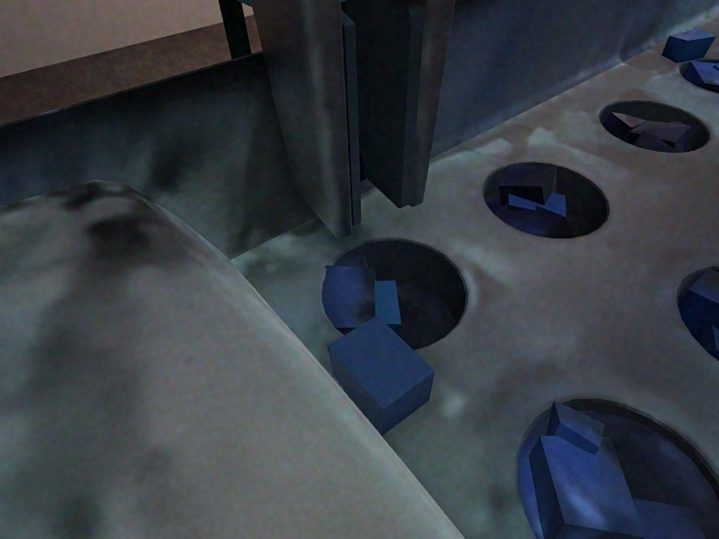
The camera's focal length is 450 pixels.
Give me the direct distance from the small blue block near (401, 373) to pixel (644, 463).
Answer: Approximately 4.7cm.
From the viewpoint of this shot, is the small blue block near (401, 373) under 20cm away?
Answer: yes
Camera distance of pixel (402, 233)?
Answer: The depth is 11.7cm.
Which one is deeper in the image, pixel (557, 220) or pixel (265, 120)?
Answer: Farther: pixel (557, 220)
Report the depth value at pixel (289, 323).
Answer: Around 9.9cm.
Guess how far pixel (644, 463) is from the lens.
Answer: Maybe 8.1cm.
Answer this for the image: pixel (260, 134) closer to the camera than pixel (571, 123)?
Answer: yes
